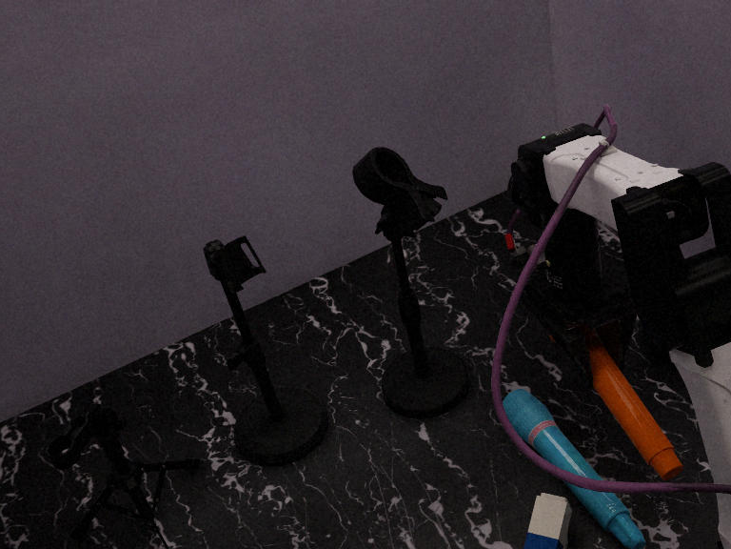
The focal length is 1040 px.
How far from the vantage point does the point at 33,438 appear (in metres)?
1.352

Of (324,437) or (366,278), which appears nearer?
(324,437)

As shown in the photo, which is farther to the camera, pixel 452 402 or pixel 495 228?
pixel 495 228

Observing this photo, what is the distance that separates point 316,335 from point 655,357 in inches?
17.33

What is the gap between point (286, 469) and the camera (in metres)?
1.231

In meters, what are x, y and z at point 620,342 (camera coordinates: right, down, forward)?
(0.271, 0.072, 1.105)

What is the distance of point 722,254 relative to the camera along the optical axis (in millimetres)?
804

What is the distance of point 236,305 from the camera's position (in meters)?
1.148

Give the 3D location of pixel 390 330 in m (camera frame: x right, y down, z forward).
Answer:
(0.033, 0.073, 1.377)

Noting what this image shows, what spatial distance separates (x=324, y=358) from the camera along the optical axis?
136.1 centimetres

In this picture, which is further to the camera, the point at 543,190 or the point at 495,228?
the point at 495,228

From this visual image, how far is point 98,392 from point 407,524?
19.27 inches

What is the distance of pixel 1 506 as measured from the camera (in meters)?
1.274

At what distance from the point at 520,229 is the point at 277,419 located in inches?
18.26

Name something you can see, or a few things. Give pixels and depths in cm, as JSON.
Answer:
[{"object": "orange microphone", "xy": [636, 429], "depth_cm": 106.9}, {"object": "black round base stand", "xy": [441, 371], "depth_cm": 127.6}, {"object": "black tripod stand", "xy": [85, 428], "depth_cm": 105.7}]

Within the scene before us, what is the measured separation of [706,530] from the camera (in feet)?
3.478

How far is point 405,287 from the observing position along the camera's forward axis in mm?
1185

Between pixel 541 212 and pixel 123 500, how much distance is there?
1.984 ft
